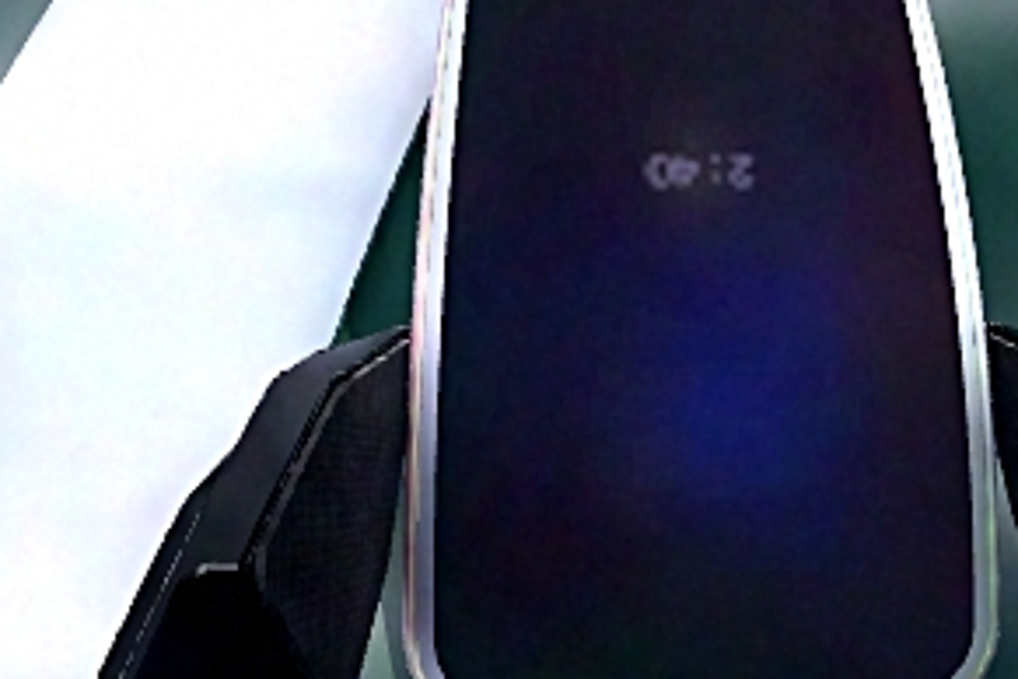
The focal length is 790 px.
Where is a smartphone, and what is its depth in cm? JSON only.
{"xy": [662, 376], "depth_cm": 9.8}
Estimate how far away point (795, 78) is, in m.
0.107
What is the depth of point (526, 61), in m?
0.109
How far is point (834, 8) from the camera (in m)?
0.110
